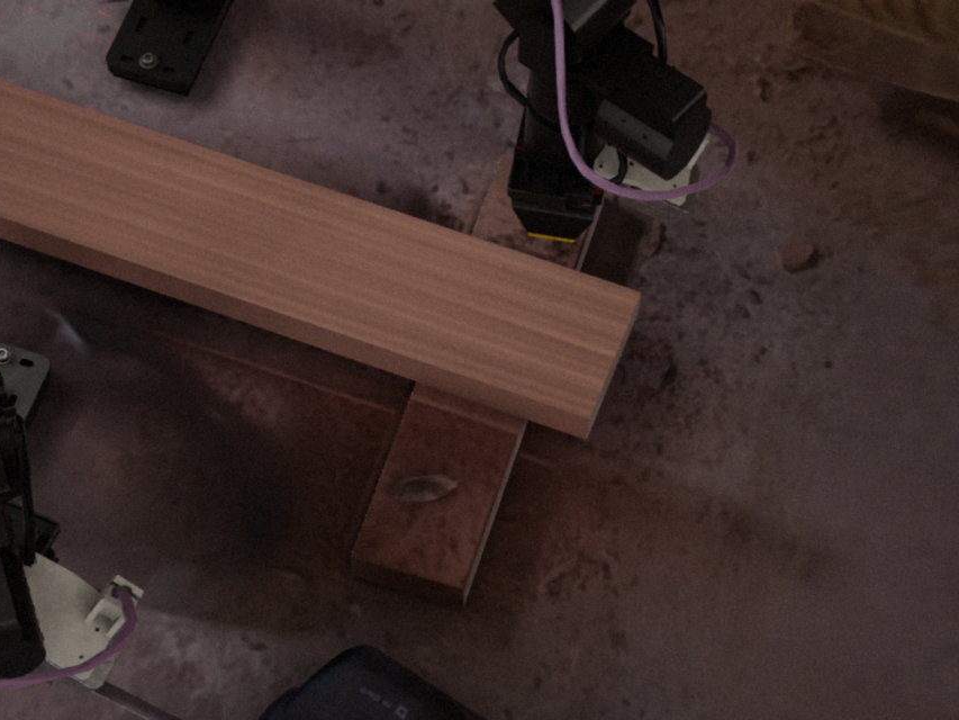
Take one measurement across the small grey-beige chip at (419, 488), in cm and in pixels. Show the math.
Actual size ≈ 4.6 cm
Endpoints: (391, 492), (456, 485)
Size in the image = √((456 - 391)² + (492 - 485)²) = 65 px
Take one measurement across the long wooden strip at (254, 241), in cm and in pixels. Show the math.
Actual size ≈ 11.8 cm
Endpoints: (230, 317), (278, 172)
Size in the image = √((278 - 230)² + (317 - 172)²) = 153 px
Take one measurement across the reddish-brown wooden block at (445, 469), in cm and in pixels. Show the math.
Actual size ≈ 14.9 cm
Endpoints: (404, 590), (469, 400)
Size in the image = √((469 - 404)² + (590 - 400)²) = 201 px
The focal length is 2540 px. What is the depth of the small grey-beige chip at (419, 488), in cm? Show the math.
Distance = focal length · actual size / size in the image = 2540 · 4.6 / 65 = 179.8 cm
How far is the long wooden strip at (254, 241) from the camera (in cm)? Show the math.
Distance = focal length · actual size / size in the image = 2540 · 11.8 / 153 = 195.9 cm
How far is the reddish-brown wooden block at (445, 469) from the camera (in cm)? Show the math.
Distance = focal length · actual size / size in the image = 2540 · 14.9 / 201 = 188.3 cm
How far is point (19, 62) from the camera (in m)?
2.018
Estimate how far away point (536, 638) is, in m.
1.756
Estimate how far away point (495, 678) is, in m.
1.741
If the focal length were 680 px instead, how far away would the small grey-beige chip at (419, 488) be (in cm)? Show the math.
Distance = focal length · actual size / size in the image = 680 · 4.6 / 65 = 48.1 cm
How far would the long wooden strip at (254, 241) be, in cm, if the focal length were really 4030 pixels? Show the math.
Distance = focal length · actual size / size in the image = 4030 · 11.8 / 153 = 310.8 cm
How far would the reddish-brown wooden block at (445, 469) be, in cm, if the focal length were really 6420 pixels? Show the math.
Distance = focal length · actual size / size in the image = 6420 · 14.9 / 201 = 475.9 cm
